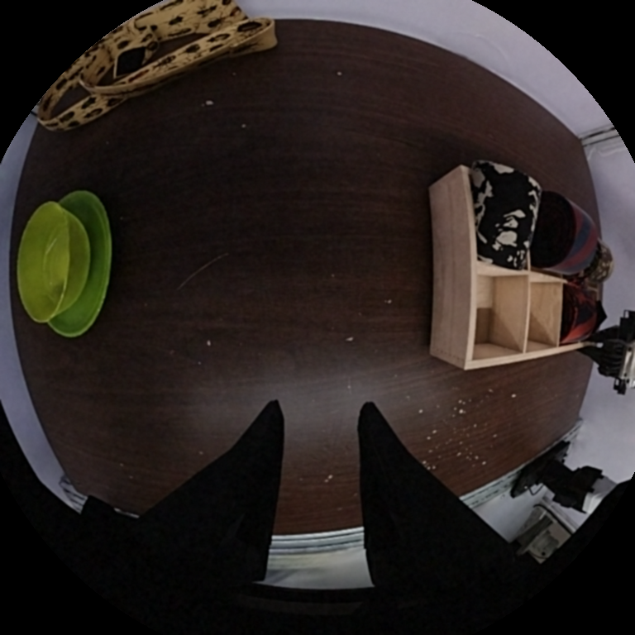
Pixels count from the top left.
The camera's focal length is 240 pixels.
Operator: Based on the hand-eye camera, up or down to aim at the yellow-green bowl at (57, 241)?
A. down
B. up
Robot: B.
Operator: Based on the hand-eye camera, up or down to aim at the patterned tan strip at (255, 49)?
A. down
B. up
Robot: B.
Operator: Based on the hand-eye camera, up or down to aim at the spot at (131, 201)?
A. down
B. up
Robot: B.
Operator: Based on the hand-eye camera, up or down to aim at the spot at (93, 399)?
A. down
B. up
Robot: A.
Operator: Based on the hand-eye camera, up or down to aim at the spot at (340, 193)?
A. up
B. down
Robot: A.
Operator: Distance, please: fingertips to the wooden compartment box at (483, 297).
A. 0.140m
B. 0.209m
Robot: B.
Operator: Left of the end effector or right of it, where's the spot at (340, 193)?
A. right
B. left
Robot: A.
Operator: What is the lateral distance, with direction, from the gripper tips to the patterned tan strip?
A. right 0.075m
B. left 0.075m
Robot: B.
